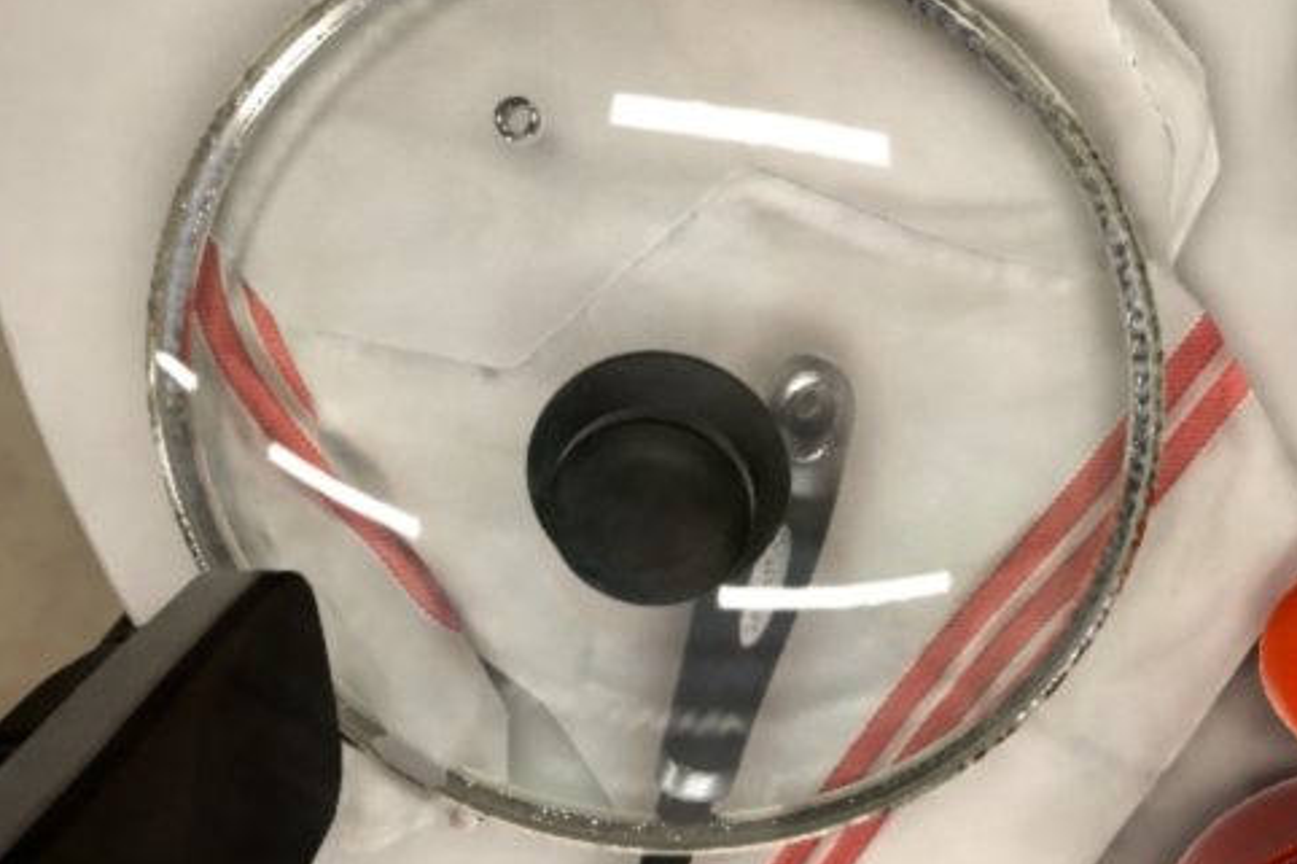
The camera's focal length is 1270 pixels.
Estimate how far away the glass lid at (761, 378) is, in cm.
30.2
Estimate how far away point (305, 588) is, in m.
0.091
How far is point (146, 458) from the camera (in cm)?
34.2
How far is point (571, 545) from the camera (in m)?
0.268
